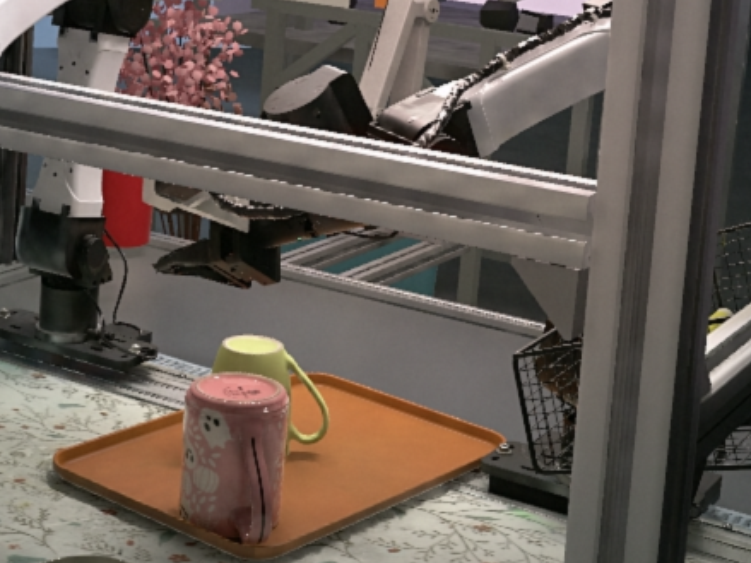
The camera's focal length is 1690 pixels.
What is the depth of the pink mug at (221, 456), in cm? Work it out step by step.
Real size ≈ 8.6 cm
Opposite edges: (181, 453), (283, 461)
Size in pixels = √((283 - 181)² + (461 - 453)²) = 102 px
Depth = focal length · real size / size in pixels = 1690 · 8.6 / 102 = 142.5 cm
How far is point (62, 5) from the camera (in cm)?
177.2
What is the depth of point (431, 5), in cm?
246.3
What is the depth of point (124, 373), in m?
1.805
